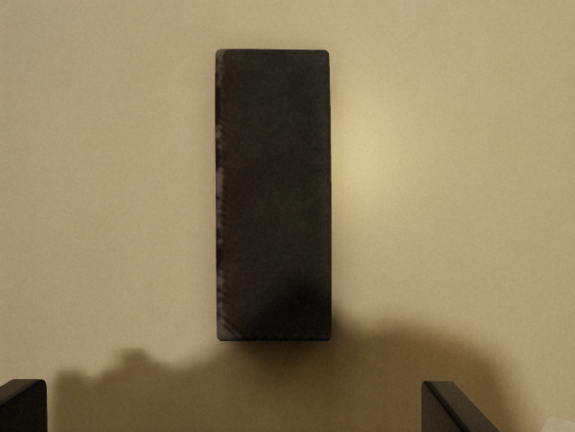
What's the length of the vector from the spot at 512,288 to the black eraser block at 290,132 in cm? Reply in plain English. About 12.9 cm, straight-line.
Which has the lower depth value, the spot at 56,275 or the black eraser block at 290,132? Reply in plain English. It looks like the black eraser block at 290,132 is nearer.
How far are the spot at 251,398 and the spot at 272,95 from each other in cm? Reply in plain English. I'd say 14.2 cm.
